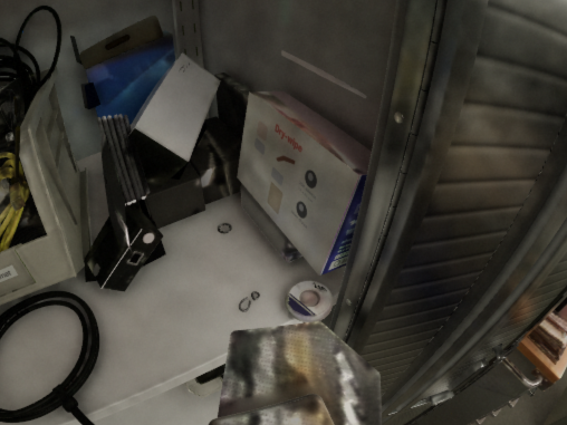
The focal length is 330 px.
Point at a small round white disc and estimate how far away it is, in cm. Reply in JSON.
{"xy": [318, 306], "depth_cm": 29.2}
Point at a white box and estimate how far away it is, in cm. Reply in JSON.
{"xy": [278, 160], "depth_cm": 28.3}
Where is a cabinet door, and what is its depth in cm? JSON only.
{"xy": [532, 75], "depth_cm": 14.0}
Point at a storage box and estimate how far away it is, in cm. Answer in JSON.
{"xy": [63, 191], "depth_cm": 30.9}
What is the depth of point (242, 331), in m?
0.17
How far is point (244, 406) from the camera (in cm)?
13.1
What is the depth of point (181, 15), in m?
0.42
